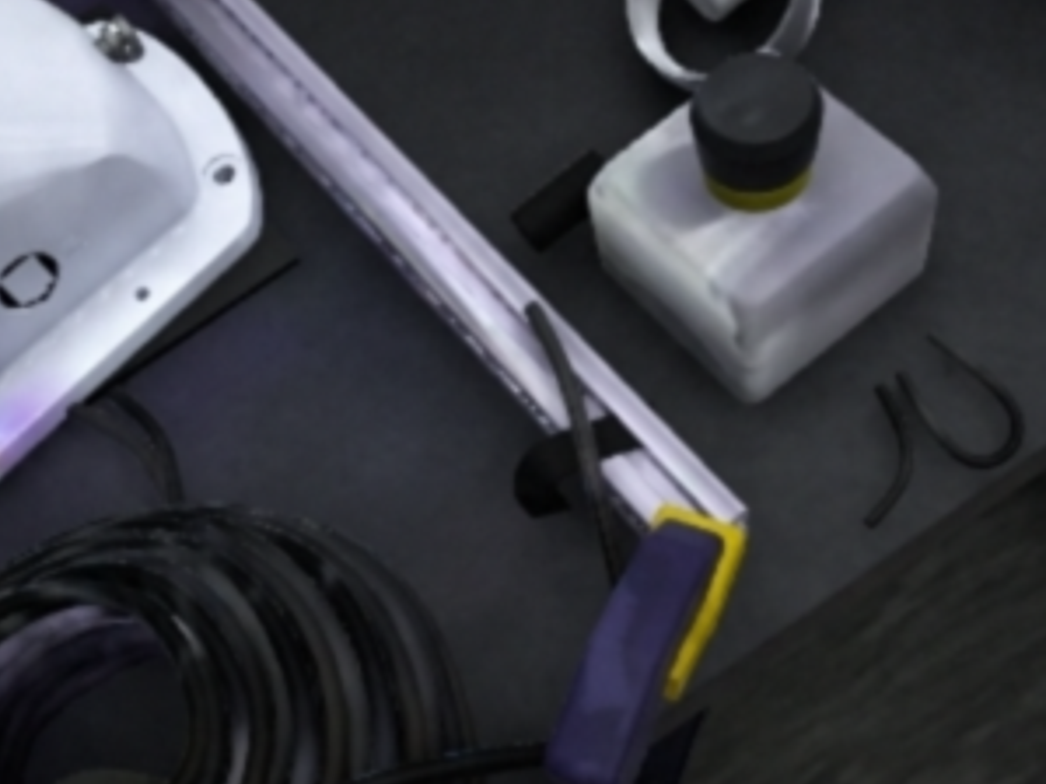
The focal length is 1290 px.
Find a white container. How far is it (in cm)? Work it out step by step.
Location: (708, 232)
Edge pixels: (640, 302), (864, 122)
Apparent size = √((864 - 640)² + (302 - 122)²) = 287 px
Actual size ≈ 9.0 cm
Depth = focal length · actual size / apparent size = 1290 · 9.0 / 287 = 40.5 cm
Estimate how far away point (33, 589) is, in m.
0.367
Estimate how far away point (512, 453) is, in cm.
42.8
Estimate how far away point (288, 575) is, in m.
0.383
